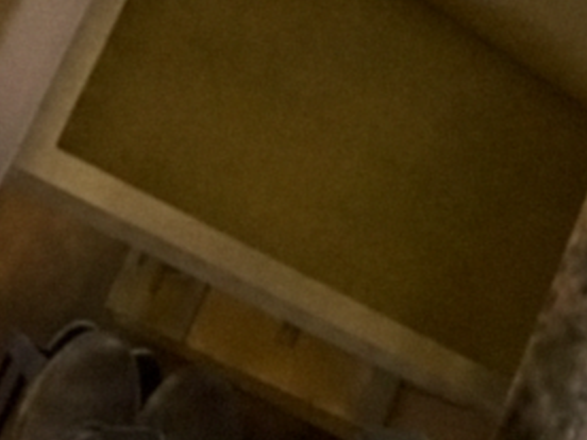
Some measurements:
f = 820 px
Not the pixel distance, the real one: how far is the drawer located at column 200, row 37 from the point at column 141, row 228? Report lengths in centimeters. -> Just about 12.2 centimeters.
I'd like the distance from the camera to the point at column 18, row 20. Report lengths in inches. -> I'd estimate 9.3 inches.
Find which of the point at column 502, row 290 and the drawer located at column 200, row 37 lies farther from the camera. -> The point at column 502, row 290, I'd say.
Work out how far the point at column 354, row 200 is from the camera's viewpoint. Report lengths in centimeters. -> The camera is 39.1 centimeters from the point at column 354, row 200.
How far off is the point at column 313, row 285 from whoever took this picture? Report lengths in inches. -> It's 11.7 inches away.
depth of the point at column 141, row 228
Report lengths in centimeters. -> Estimated at 27.0 centimeters.
